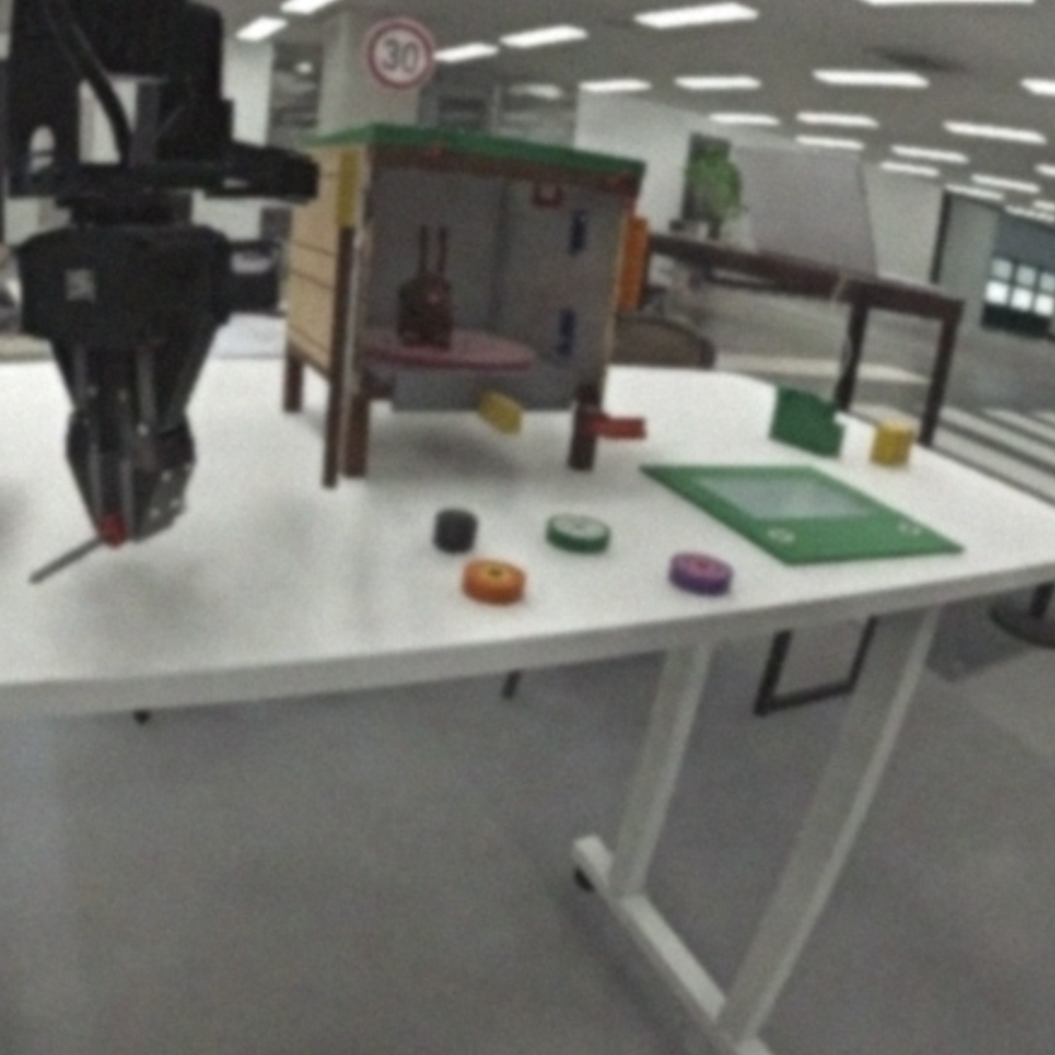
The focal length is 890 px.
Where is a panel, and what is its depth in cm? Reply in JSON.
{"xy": [776, 510], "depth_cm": 57.0}
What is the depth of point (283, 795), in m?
1.458
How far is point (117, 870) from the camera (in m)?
1.242
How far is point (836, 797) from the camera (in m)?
0.797
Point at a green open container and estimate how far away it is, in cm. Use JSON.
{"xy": [812, 421], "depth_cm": 73.8}
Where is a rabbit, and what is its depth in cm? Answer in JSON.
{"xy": [421, 295], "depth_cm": 58.1}
